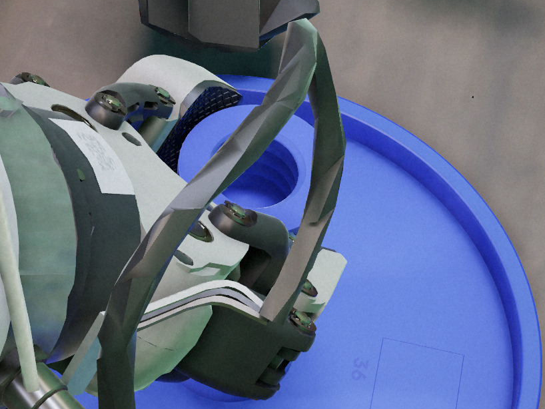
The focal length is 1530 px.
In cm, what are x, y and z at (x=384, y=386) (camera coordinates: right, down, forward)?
(3.6, 5.9, 49.1)

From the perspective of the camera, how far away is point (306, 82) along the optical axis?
0.849ft

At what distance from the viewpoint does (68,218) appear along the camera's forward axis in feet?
0.934

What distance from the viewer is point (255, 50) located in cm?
52.7

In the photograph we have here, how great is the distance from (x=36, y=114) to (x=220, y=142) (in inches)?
4.65

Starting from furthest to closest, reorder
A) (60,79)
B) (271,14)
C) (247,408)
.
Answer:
(60,79) → (271,14) → (247,408)

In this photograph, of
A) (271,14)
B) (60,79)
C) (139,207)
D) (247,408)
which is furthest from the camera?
(60,79)

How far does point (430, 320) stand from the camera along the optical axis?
0.506 metres

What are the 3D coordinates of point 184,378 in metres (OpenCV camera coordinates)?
(-0.022, 0.043, 0.380)

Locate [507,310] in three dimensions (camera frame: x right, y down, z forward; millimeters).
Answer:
(78, 35, 508)

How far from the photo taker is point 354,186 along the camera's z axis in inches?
21.00

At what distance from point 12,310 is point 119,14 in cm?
32.6

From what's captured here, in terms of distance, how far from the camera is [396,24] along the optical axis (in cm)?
58.4

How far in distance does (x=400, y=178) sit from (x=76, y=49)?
13.0cm

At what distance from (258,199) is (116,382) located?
196mm

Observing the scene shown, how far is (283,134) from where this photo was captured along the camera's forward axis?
16.57 inches

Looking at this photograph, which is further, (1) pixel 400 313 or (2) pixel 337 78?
(2) pixel 337 78

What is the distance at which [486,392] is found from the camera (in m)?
0.493

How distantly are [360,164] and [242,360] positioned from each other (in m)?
0.194

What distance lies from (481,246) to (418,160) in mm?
37

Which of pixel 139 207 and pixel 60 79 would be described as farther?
pixel 60 79

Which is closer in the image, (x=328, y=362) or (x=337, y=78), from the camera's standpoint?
(x=328, y=362)

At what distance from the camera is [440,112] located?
56.3 centimetres
